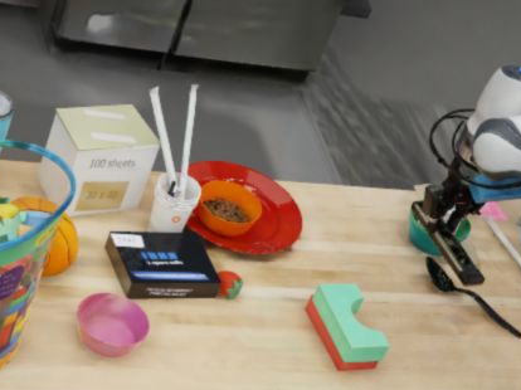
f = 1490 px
Q1. Hey, how wide's the flat black box at (x=146, y=262)?
[a] 18 centimeters
[b] 2 centimeters
[c] 4 centimeters
[d] 8 centimeters
A1. a

Q2. How far would I have to move to get from the light green block at (x=366, y=344) to the wrapped straw at (x=190, y=103) in a straight line?
[a] 52 centimeters
[b] 80 centimeters
[c] 122 centimeters
[d] 34 centimeters
A2. a

